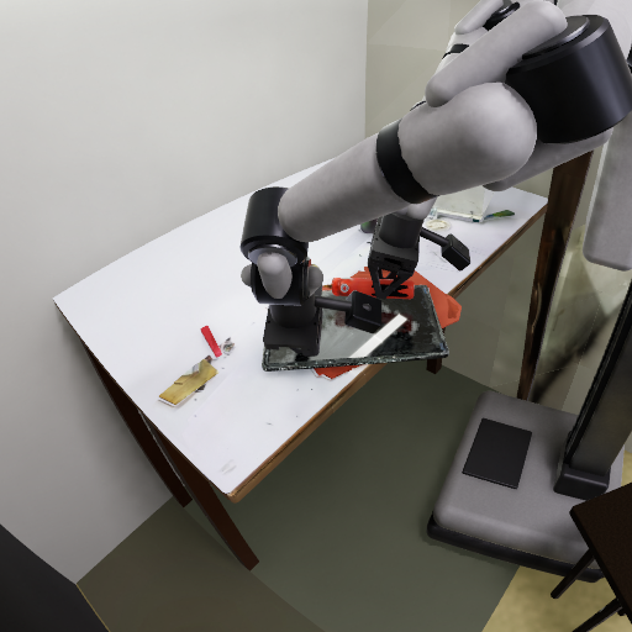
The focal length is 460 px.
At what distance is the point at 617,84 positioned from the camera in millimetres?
213

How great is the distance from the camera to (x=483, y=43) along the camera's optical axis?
237 millimetres

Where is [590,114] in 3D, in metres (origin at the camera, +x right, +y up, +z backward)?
(0.161, 0.127, -0.226)

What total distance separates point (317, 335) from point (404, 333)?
0.549 ft

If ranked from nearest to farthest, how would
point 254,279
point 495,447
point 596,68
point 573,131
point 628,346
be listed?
point 596,68 → point 573,131 → point 254,279 → point 628,346 → point 495,447

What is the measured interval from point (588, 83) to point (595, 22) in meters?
0.048

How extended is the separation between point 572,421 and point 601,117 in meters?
1.162

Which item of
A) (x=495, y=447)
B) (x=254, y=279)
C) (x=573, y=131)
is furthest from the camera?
(x=495, y=447)

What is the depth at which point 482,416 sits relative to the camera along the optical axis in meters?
1.219

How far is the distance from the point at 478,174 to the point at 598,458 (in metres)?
0.921

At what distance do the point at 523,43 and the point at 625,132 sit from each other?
39.7 centimetres

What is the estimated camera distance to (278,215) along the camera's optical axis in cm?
39.7

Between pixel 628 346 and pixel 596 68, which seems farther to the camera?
pixel 628 346

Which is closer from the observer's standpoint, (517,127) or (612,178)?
(517,127)

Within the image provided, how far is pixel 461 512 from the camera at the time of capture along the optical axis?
100.0 centimetres

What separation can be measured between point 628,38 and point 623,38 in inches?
0.73

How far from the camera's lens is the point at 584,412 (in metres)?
0.885

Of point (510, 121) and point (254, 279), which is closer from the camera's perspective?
point (510, 121)

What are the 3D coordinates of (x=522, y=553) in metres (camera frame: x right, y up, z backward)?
(0.481, -0.604, -0.957)

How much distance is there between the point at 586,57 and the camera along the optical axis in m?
0.204

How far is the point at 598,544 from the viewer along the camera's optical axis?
62.4 centimetres

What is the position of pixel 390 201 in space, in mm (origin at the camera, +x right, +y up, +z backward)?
(52, 82, -321)

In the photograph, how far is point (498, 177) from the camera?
268 mm
